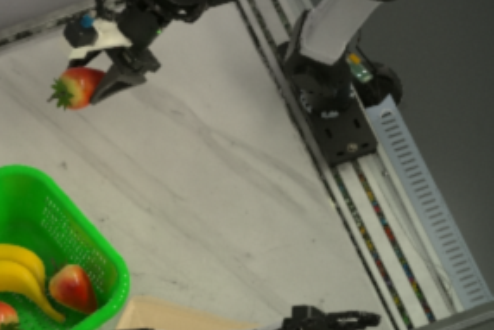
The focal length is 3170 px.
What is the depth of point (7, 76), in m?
4.30
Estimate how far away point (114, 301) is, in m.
4.00
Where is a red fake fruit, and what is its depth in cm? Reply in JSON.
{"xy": [78, 284], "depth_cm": 406.6}
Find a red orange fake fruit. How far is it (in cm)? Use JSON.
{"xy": [75, 97], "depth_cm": 413.9}
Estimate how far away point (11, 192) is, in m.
4.13
